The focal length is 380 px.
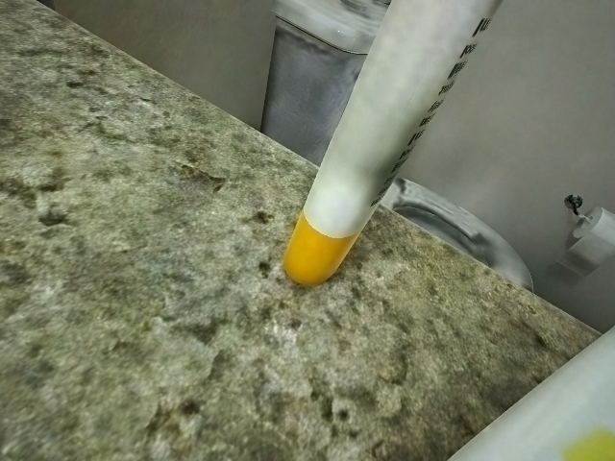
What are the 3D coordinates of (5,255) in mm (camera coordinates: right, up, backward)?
(-95, -8, -119)

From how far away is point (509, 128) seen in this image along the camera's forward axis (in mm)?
1195

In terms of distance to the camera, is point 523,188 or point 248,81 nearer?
point 248,81

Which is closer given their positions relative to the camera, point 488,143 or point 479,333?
point 479,333

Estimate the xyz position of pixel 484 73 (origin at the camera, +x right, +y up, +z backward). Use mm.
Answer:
(533, 473, -1148)

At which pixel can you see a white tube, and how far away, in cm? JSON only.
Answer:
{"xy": [422, 60], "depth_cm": 8.9}

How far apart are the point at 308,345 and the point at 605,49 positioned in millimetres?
1278

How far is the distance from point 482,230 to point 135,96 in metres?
1.041

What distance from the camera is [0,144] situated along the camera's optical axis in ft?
0.493

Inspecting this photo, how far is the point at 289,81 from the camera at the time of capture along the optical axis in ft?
2.454

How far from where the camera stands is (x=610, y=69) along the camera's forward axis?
1019mm

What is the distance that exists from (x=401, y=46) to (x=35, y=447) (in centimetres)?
12.7

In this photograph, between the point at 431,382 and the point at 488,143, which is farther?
the point at 488,143

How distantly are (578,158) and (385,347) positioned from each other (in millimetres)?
1312

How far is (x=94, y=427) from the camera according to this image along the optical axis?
3.78 inches

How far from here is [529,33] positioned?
1.053 metres

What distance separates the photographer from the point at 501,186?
129.7 cm

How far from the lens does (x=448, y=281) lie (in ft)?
0.597
